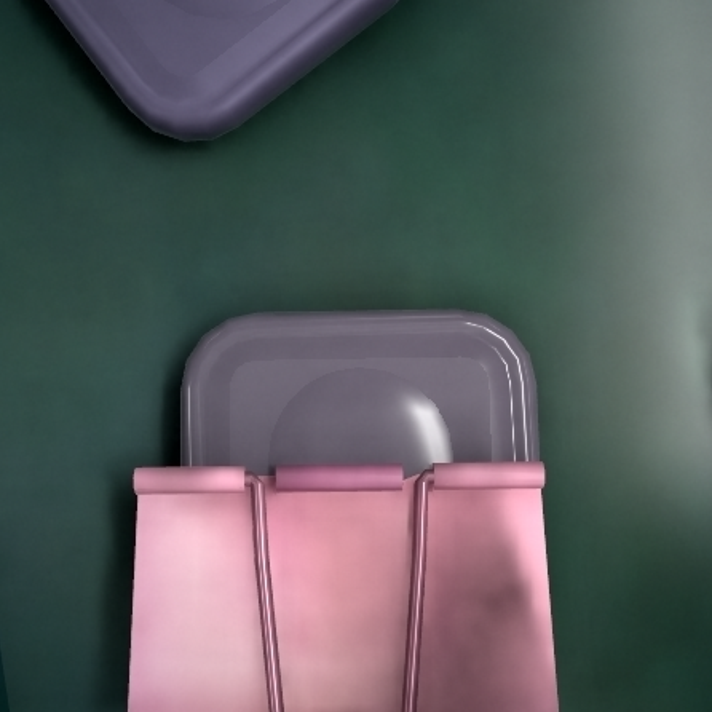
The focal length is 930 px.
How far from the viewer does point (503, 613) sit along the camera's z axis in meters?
0.114

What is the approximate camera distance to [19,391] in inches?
5.21

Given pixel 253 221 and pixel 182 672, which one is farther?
pixel 253 221

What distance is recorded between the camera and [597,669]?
0.445ft

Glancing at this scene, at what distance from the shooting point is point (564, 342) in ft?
0.440

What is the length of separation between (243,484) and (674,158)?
7.6 cm

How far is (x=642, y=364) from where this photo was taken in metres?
0.135

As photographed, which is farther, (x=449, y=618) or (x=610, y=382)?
(x=610, y=382)

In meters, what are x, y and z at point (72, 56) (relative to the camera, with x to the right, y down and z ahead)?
(-0.040, -0.042, 0.131)

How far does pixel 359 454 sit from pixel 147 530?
0.094 ft

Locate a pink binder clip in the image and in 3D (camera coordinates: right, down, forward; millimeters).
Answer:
[237,634], at (-15, 34, 113)

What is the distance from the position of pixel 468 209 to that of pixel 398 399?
0.103 feet

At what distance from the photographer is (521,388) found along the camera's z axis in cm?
12.2

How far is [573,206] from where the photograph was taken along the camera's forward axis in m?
0.134

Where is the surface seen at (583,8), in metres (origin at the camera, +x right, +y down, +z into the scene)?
(0.032, -0.049, 0.133)

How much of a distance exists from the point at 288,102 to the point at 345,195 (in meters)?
0.015

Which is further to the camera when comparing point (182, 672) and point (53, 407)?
point (53, 407)

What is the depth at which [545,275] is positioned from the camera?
13.4 centimetres
